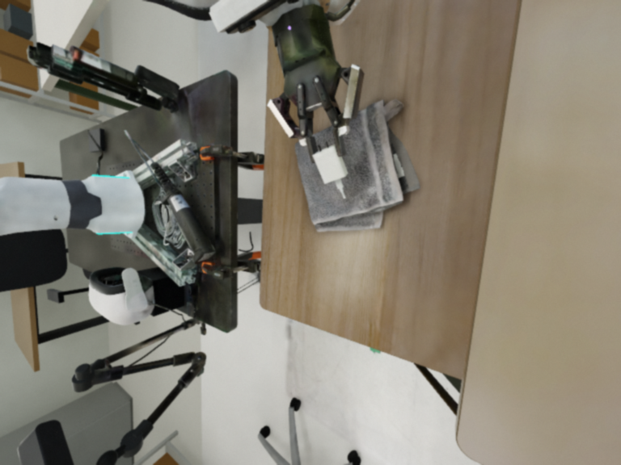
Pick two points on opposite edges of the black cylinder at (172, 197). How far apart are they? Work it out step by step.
Actual span ≈ 26.6 cm
Endpoints: (153, 162), (206, 260)
Span in pixels = √((206 − 153)² + (260 − 162)²) = 111 px
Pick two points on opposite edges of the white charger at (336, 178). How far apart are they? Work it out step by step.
Actual span ≈ 8.4 cm
Endpoints: (324, 149), (344, 198)
Span in pixels = √((344 − 324)² + (198 − 149)²) = 53 px
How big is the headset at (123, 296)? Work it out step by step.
Actual span ≈ 15.0 cm
Endpoints: (88, 296), (154, 296)
Span in pixels = 154 − 88 = 66 px
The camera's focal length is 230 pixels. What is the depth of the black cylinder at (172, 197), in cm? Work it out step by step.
Distance from the camera = focal length × actual span ÷ span in pixels = 230 × 26.6 ÷ 111 = 55.1 cm
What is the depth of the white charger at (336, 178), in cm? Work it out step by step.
Distance from the camera = focal length × actual span ÷ span in pixels = 230 × 8.4 ÷ 53 = 36.5 cm
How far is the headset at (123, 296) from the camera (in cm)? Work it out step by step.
Distance from the camera = focal length × actual span ÷ span in pixels = 230 × 15.0 ÷ 66 = 52.3 cm
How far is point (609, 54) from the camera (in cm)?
17.3
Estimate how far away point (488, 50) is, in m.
0.31
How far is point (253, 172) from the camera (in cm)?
147.9
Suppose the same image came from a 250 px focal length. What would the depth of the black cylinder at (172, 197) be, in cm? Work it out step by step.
Distance from the camera = focal length × actual span ÷ span in pixels = 250 × 26.6 ÷ 111 = 59.9 cm
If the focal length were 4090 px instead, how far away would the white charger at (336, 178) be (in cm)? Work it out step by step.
Distance from the camera = focal length × actual span ÷ span in pixels = 4090 × 8.4 ÷ 53 = 648.2 cm
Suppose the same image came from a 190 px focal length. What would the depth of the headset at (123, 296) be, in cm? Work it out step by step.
Distance from the camera = focal length × actual span ÷ span in pixels = 190 × 15.0 ÷ 66 = 43.2 cm
